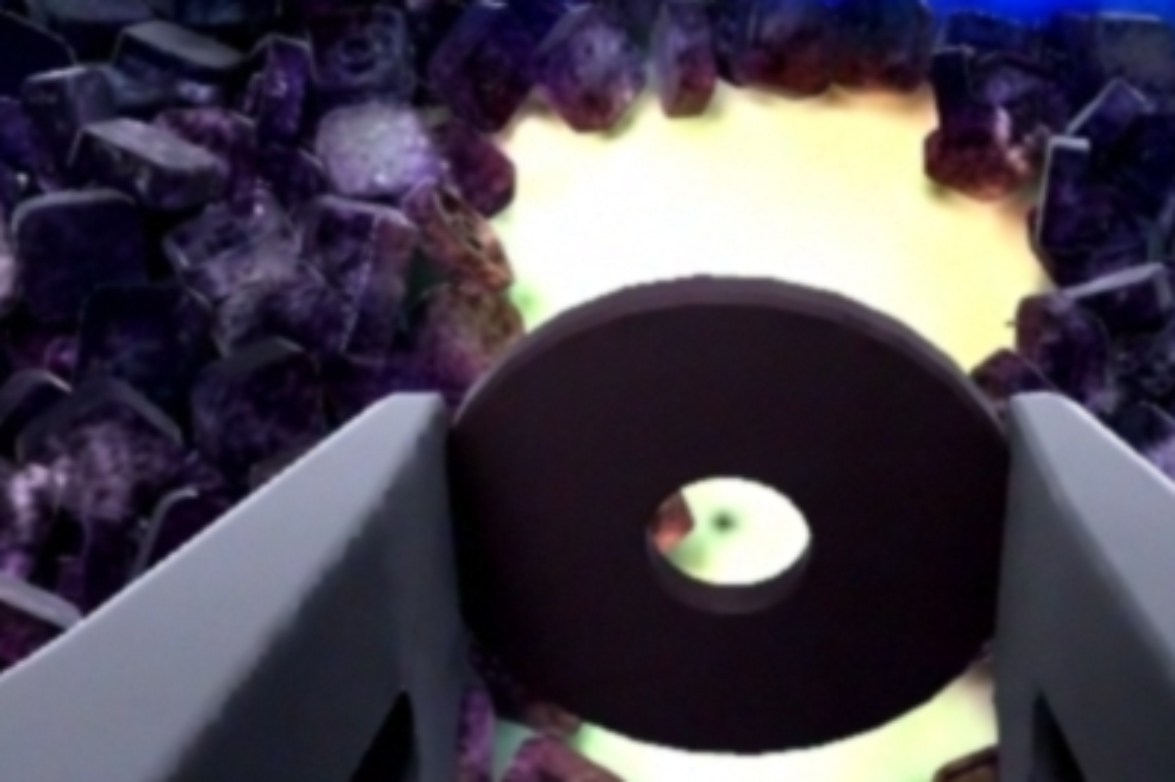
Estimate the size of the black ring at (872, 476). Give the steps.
Actual size ≈ 2.7 cm
Opposite edges: (451, 514), (1005, 514)
Size in the image = 1005 - 451 = 554 px
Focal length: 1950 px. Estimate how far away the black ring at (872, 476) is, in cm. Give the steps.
Depth = focal length · actual size / size in the image = 1950 · 2.7 / 554 = 9.5 cm
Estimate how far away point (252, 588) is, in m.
0.067
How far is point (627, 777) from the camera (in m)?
0.306
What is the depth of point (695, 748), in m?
0.103
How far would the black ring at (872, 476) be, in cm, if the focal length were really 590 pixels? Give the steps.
Depth = focal length · actual size / size in the image = 590 · 2.7 / 554 = 2.9 cm
